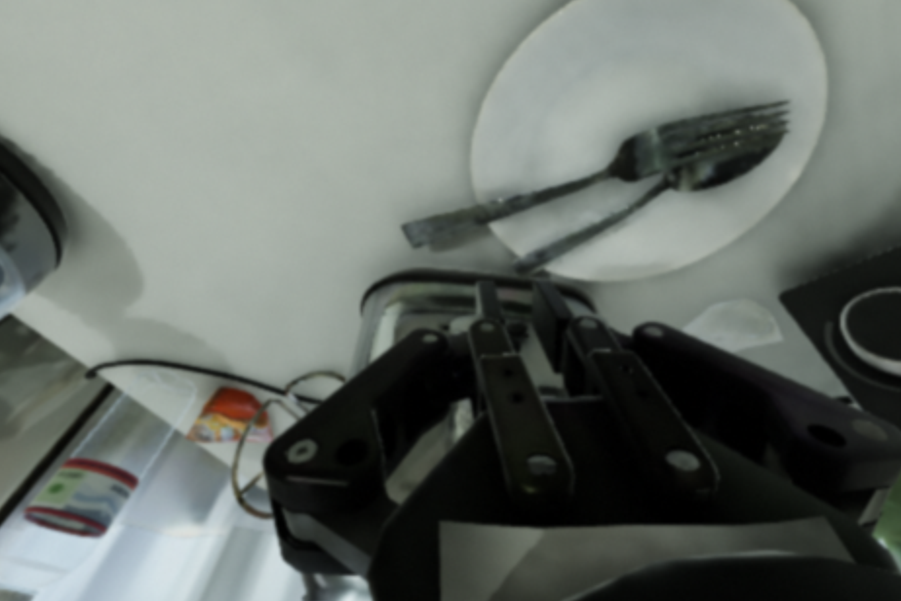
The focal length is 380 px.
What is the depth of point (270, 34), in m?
0.198
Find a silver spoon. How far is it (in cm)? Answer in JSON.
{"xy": [683, 174], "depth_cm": 21.7}
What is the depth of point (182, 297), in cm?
34.0
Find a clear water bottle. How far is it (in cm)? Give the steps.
Pixel: (71, 521)
Opposite edges: (66, 462), (122, 509)
Size in the image = √((122 − 66)² + (509 − 462)²) = 73 px
Physical size ≈ 6.4 cm
Distance from the camera = focal length × physical size / size in the image = 380 × 6.4 / 73 = 33.3 cm
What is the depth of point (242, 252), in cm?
29.8
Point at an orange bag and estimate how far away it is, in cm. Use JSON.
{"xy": [209, 426], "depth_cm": 45.1}
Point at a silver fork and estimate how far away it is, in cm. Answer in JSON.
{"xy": [634, 157], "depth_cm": 20.7}
